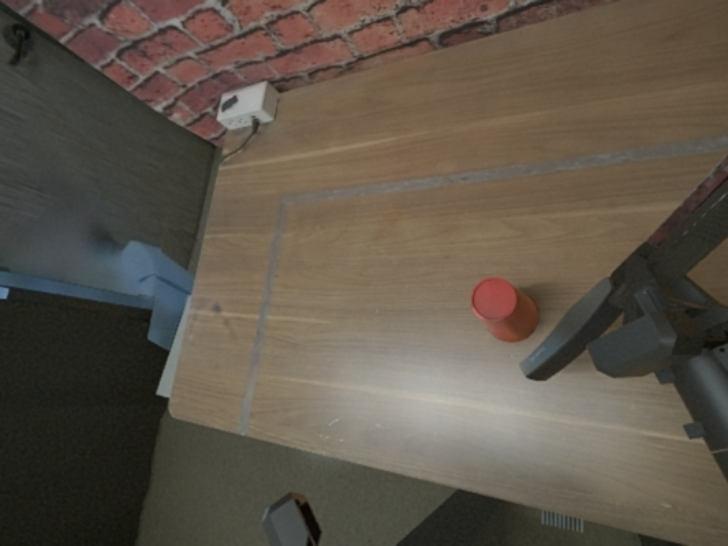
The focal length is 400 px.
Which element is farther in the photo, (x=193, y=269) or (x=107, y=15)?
(x=193, y=269)

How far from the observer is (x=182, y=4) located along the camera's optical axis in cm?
71.7

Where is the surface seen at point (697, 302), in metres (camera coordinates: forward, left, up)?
(0.325, -0.283, -0.025)

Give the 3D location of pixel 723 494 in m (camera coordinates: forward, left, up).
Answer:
(0.412, -0.388, -0.240)

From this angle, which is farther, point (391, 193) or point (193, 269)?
point (193, 269)

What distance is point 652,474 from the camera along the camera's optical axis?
444mm

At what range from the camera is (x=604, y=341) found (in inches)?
10.90

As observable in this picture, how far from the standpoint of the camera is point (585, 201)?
0.548 meters

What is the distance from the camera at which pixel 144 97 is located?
960mm

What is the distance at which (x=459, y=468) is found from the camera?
21.44 inches

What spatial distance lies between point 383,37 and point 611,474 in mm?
772

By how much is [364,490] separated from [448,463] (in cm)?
109.1

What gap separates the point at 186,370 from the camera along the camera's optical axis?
844 mm

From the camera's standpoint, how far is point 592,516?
0.462 meters

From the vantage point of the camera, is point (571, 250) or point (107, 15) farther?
point (107, 15)

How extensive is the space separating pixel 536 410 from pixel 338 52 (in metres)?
0.725

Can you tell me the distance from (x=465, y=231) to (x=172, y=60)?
2.417 ft
